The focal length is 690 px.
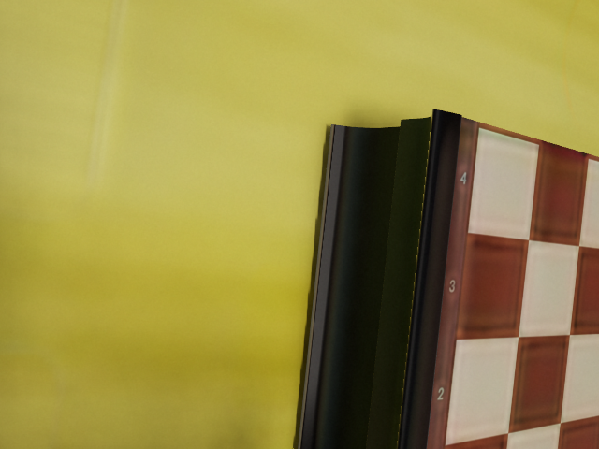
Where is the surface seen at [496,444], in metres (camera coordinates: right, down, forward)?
(0.051, 0.058, 0.181)

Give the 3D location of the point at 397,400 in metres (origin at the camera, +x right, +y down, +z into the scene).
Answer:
(0.024, 0.043, 0.168)

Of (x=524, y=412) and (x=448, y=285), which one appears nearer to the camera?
(x=448, y=285)

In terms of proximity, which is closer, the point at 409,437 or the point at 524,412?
the point at 409,437

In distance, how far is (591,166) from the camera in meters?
0.202

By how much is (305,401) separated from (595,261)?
0.097 m

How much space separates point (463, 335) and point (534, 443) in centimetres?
4.9

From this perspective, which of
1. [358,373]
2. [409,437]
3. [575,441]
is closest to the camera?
[409,437]

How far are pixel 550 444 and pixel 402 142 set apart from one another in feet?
0.323

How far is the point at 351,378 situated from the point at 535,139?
79 mm

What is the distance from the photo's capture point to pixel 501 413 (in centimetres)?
18.1

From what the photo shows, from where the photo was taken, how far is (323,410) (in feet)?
0.603

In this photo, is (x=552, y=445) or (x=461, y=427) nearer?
(x=461, y=427)

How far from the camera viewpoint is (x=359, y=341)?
0.180 metres

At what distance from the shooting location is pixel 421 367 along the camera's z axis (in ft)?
0.517

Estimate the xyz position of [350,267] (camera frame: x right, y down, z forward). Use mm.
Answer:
(14, 11, 183)

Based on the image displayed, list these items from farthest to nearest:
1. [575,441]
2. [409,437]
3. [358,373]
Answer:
[575,441]
[358,373]
[409,437]

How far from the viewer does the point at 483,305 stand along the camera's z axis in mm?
173

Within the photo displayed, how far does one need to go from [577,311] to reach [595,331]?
14 millimetres

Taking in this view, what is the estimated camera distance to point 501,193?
0.174m

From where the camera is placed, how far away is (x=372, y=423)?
0.174 metres

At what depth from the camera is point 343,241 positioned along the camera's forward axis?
18.4 cm

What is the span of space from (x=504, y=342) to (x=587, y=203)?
0.174 feet
